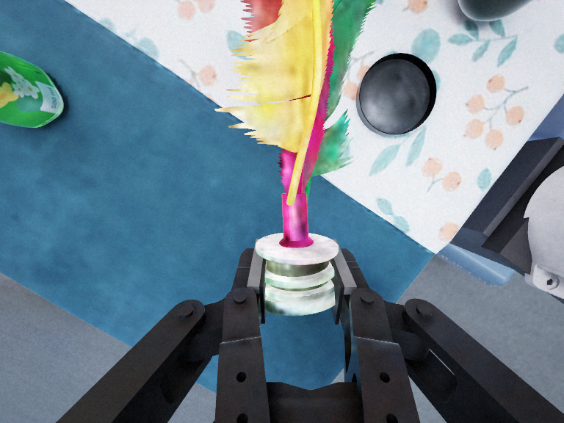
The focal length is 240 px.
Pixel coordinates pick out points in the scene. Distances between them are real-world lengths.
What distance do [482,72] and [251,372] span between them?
372 millimetres

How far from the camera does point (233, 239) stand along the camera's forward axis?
304 millimetres

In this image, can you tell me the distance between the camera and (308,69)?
0.083m

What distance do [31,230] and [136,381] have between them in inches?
14.38

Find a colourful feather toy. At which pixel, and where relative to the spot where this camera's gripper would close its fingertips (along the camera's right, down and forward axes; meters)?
(283,37), offset (-0.007, -0.081, -0.052)

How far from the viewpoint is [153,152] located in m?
0.289

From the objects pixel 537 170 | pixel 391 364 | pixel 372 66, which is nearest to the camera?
pixel 391 364

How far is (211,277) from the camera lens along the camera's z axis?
31.2 centimetres

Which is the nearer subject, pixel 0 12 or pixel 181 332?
pixel 181 332

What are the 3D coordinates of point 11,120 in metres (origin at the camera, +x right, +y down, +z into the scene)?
(-0.274, -0.092, 0.244)

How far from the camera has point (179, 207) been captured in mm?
299

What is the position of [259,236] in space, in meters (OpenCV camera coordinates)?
(-0.028, 0.032, 0.303)

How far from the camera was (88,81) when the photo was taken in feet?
0.908

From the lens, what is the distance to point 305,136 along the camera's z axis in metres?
0.092

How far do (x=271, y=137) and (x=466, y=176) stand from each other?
303 mm

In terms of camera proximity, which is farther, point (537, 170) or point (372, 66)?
point (537, 170)

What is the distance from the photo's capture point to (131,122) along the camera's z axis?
284 millimetres

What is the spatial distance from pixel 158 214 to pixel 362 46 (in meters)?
0.309
